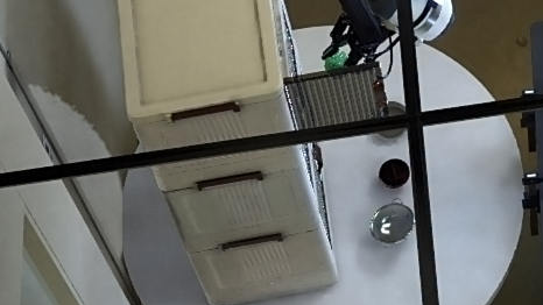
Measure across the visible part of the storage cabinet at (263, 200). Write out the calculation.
True size: about 29.3 cm
Edge pixels: (177, 230), (314, 184)
Apparent size = sqrt((314 - 177)^2 + (230 - 184)^2) = 145 px
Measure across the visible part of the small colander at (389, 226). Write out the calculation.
True size: about 9.8 cm
Edge pixels: (377, 239), (408, 207)
Apparent size = sqrt((408 - 377)^2 + (239 - 207)^2) = 45 px
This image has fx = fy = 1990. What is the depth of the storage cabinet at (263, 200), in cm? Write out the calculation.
Distance = focal length * true size / apparent size = 1990 * 29.3 / 145 = 402.1 cm
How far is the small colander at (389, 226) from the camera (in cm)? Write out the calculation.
Distance = focal length * true size / apparent size = 1990 * 9.8 / 45 = 433.4 cm
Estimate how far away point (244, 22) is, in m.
3.746
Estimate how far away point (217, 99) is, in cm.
364.7
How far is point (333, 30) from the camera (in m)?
4.033
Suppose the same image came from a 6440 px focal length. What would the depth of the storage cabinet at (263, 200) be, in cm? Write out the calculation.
Distance = focal length * true size / apparent size = 6440 * 29.3 / 145 = 1301.3 cm
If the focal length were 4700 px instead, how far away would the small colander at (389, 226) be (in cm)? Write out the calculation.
Distance = focal length * true size / apparent size = 4700 * 9.8 / 45 = 1023.6 cm
